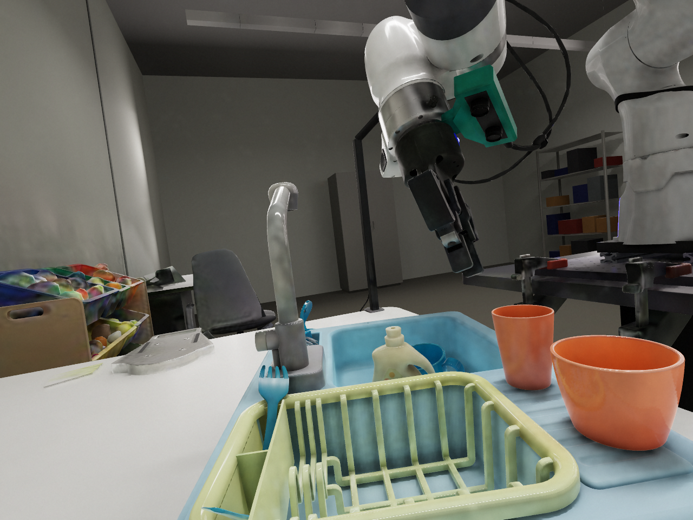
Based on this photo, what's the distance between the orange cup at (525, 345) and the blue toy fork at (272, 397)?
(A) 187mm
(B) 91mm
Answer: A
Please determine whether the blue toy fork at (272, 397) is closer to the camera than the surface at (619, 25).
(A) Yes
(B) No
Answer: A
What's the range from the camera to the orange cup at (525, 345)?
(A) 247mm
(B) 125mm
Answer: A
